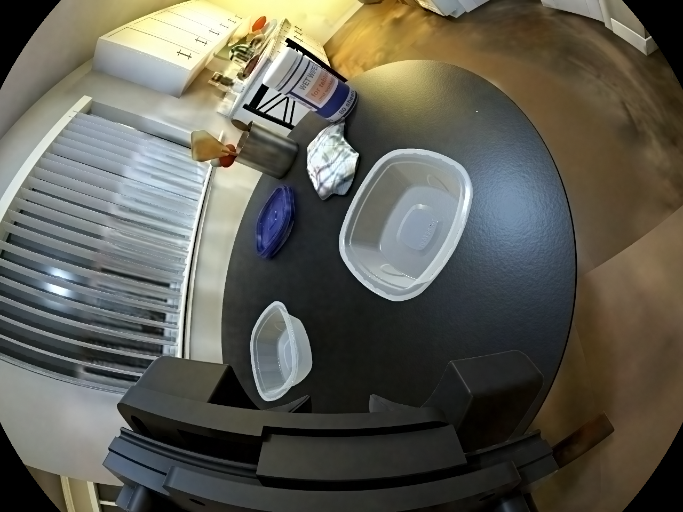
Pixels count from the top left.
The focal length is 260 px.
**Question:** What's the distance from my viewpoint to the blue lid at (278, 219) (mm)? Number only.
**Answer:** 664

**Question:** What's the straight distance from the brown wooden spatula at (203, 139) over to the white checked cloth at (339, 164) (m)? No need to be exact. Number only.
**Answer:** 0.40

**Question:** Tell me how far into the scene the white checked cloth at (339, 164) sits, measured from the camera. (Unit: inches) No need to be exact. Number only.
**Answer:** 20

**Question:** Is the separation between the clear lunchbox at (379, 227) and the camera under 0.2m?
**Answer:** No.

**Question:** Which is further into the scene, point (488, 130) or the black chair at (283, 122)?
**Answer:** black chair at (283, 122)

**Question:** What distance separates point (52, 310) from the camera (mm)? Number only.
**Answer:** 648

